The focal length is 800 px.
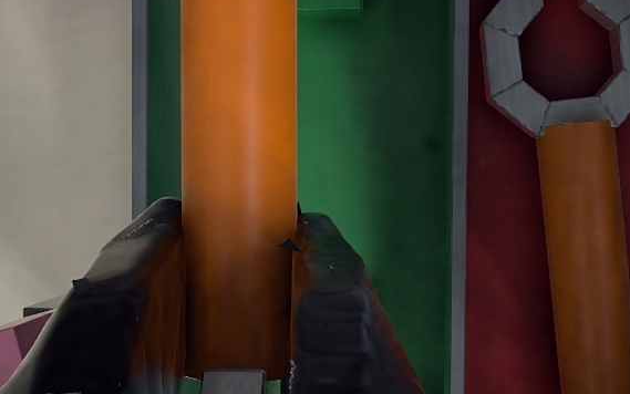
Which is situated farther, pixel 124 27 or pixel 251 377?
pixel 124 27

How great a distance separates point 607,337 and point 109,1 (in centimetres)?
13.7

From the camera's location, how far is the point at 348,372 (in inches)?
2.95

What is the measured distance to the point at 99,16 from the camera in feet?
0.643

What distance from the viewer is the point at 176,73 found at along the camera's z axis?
0.543 ft

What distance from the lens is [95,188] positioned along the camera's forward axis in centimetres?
19.7

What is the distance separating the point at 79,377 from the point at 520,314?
12.6 cm

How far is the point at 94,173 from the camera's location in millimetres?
197

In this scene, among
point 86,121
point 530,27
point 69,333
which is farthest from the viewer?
point 86,121

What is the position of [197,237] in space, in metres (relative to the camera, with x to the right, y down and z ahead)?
(-0.015, 0.005, 0.104)

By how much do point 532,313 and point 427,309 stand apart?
0.90 inches

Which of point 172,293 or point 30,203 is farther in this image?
point 30,203

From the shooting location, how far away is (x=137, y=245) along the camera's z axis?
0.094m

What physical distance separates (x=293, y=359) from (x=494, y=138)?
0.112 m

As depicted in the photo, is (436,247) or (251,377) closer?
(251,377)

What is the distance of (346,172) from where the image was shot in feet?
0.598

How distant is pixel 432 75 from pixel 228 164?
8.9cm

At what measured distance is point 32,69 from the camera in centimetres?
19.8

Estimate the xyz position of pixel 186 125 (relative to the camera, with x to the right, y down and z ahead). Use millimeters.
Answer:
(-17, -9, 105)

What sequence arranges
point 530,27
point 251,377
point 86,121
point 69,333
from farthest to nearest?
point 86,121
point 530,27
point 251,377
point 69,333

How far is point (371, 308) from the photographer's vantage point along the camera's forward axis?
83mm

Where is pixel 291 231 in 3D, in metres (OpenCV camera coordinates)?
(-0.003, 0.005, 0.106)

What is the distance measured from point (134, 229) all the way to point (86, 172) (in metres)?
0.103
